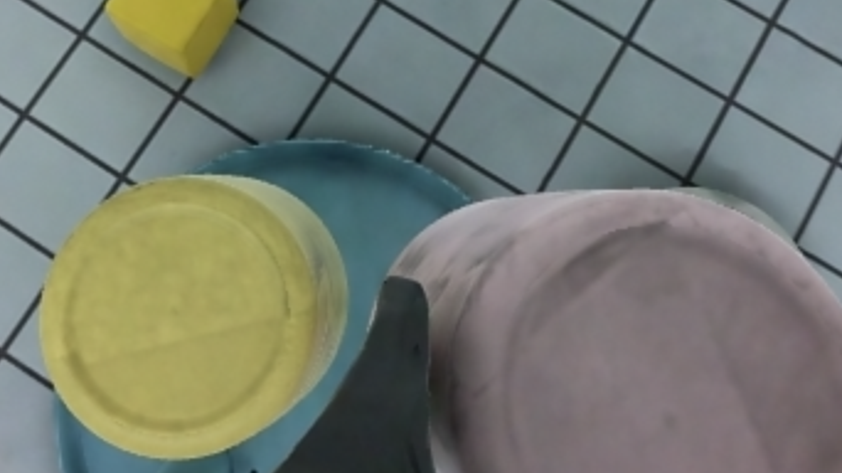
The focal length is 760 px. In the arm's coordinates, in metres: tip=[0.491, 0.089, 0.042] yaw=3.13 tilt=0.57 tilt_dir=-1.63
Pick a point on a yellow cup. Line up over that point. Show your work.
Yellow cup: at (193, 363)
Going straight down, the gripper lands at: (547, 329)
Offset right in the image ≈ -0.072 m
Offset up in the image ≈ -0.011 m
Image right, in the arm's axes = (cos(yaw), sin(yaw)) = (cos(3.13), sin(3.13)) = (-1.000, 0.012)
Image up, in the arm's axes = (-sin(yaw), cos(yaw)) = (-0.012, -1.000)
Move = offset right × image right + offset up × image up = -0.072 × (-1.000, 0.012) + (-0.011) × (-0.012, -1.000) = (0.072, 0.010) m
New position = tip + move = (0.491, 0.089) + (0.072, 0.010) = (0.563, 0.099) m
Length of the move = √(0.072² + 0.010²) = 0.073 m
Already lined up (within 0.02 m)? 0.073 ≥ 0.02, so no
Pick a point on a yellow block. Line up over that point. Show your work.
Yellow block: at (158, 20)
Going straight down, the gripper lands at: (547, 329)
Offset right in the image ≈ -0.112 m
Offset up in the image ≈ 0.097 m
Image right, in the arm's axes = (cos(yaw), sin(yaw)) = (cos(3.13), sin(3.13)) = (-1.000, 0.012)
Image up, in the arm's axes = (-sin(yaw), cos(yaw)) = (-0.012, -1.000)
Move = offset right × image right + offset up × image up = -0.112 × (-1.000, 0.012) + 0.097 × (-0.012, -1.000) = (0.111, -0.098) m
New position = tip + move = (0.491, 0.089) + (0.111, -0.098) = (0.602, -0.009) m
Length of the move = √(0.111² + (-0.098)²) = 0.148 m
Already lined up (within 0.02 m)? 0.148 ≥ 0.02, so no
